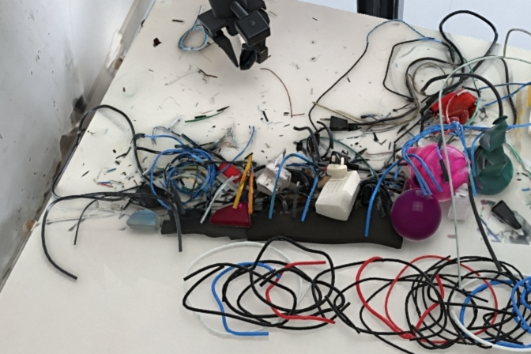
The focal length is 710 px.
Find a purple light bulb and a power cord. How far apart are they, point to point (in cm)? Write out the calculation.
Purple light bulb: at (411, 215), depth: about 106.9 cm
Power cord: at (338, 124), depth: about 122.7 cm
Gap across the image: about 18.0 cm
Depth gap = 122.7 - 106.9 = 15.8 cm
Distance = sqrt(gap across the image^2 + depth gap^2) = sqrt(18.0^2 + 15.8^2) = 24.0 cm
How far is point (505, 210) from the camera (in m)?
1.140
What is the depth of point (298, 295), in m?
1.081
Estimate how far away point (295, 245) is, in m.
1.118
